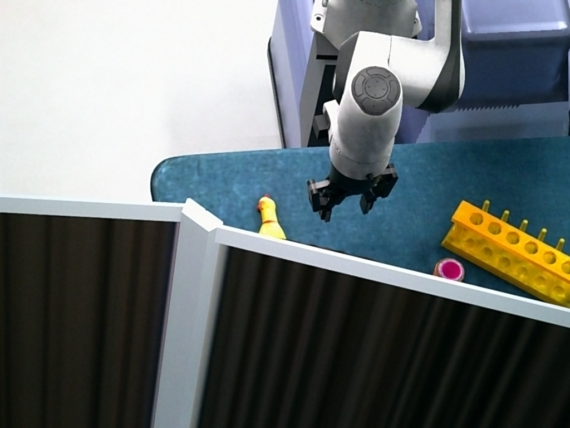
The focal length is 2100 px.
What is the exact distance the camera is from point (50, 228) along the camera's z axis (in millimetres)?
2148

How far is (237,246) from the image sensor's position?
212.8 cm

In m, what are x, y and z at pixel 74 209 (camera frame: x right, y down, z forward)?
(-0.212, -0.005, 2.116)

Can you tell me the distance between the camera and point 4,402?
8.206ft

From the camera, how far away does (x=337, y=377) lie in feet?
7.764

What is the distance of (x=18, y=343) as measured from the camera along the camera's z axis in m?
2.369

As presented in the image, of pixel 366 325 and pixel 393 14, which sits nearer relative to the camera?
pixel 366 325

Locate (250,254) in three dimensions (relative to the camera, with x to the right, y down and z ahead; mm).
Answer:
(-35, 42, 2173)

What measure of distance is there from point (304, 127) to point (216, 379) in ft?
4.432

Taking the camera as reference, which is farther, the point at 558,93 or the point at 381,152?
the point at 558,93

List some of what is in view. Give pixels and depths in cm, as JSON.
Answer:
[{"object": "yellow test tube rack", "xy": [501, 249], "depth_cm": 330.5}, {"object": "yellow rubber chicken", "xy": [269, 228], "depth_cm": 326.6}, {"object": "pink cup", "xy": [452, 271], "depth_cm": 324.9}]

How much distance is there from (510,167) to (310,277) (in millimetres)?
1261

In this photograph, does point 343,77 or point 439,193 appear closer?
point 343,77

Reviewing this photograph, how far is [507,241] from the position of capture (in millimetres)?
3314

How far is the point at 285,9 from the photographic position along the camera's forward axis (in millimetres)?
3979

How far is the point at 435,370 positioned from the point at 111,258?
1.246ft

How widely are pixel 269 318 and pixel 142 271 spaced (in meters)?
0.156

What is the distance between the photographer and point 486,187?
11.078 feet
